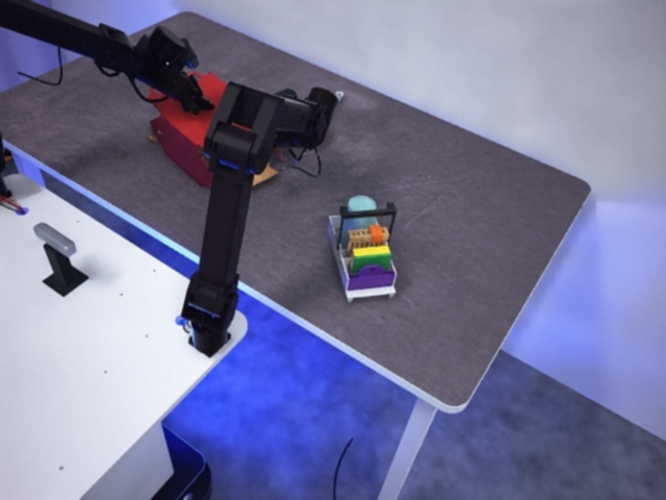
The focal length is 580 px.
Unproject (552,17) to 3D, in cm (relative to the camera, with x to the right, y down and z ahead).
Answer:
(48.9, -51.9, 129.2)

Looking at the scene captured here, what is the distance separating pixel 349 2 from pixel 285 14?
0.233m

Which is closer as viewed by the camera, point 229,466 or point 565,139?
point 565,139

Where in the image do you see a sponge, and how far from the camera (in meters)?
(369,256), 1.085 meters

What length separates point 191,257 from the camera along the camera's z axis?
3.916ft

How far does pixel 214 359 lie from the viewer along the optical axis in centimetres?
101.6

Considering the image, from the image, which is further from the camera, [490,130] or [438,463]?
[438,463]

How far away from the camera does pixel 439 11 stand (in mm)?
1433

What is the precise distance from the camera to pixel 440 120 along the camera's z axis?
1596 millimetres

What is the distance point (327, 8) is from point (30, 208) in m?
0.938

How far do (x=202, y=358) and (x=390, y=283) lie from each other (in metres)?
0.383

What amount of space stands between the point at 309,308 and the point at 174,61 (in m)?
0.583

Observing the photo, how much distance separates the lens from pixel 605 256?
61.82 inches

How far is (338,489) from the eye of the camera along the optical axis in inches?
64.45

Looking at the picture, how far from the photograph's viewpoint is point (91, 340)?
3.349ft

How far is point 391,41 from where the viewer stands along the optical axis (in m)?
1.556

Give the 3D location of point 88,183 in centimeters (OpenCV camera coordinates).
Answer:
(-54.5, -14.8, 129.3)

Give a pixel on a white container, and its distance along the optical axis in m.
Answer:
(358,288), 1.121 m

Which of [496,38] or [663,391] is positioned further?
[663,391]
